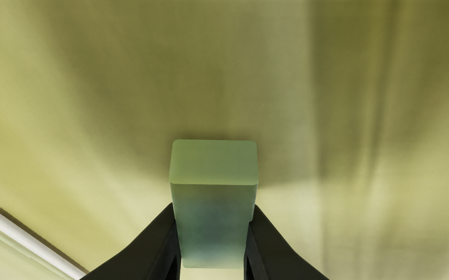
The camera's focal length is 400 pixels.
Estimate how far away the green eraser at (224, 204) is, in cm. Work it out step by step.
True span: about 1.9 cm
Opposite edges: (172, 203), (254, 205)
Apparent span = sqrt((254 - 172)^2 + (205 - 203)^2) = 82 px
Distance = focal length * true span / apparent span = 400 * 1.9 / 82 = 9.3 cm
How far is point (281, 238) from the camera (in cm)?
8.7
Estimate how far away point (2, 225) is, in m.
0.143
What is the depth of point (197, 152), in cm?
9.0
